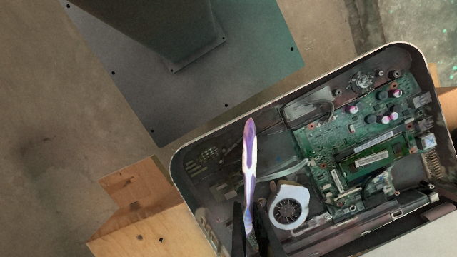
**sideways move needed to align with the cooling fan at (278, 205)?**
4.1 cm right to line up with the cooling fan at (278, 205).

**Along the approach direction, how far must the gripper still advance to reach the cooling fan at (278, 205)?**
3.1 cm more.

